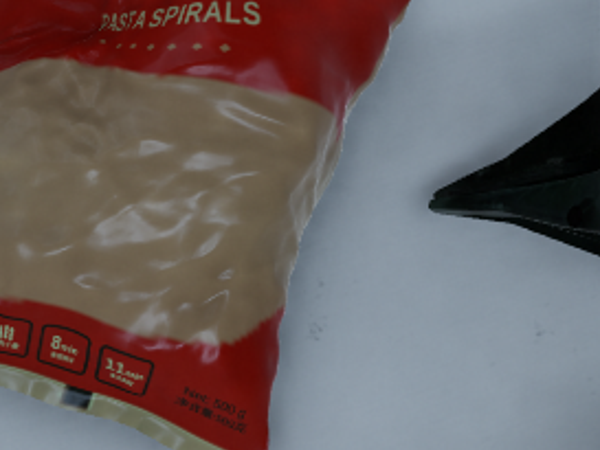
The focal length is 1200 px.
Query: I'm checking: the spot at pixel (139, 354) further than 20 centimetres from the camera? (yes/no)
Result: yes
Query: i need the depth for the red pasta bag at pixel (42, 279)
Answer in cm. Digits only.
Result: 41.4
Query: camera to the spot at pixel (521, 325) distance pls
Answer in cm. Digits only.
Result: 48.7
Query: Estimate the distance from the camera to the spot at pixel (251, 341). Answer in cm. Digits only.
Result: 43.1
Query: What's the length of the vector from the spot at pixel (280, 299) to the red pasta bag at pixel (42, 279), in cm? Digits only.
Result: 8.7
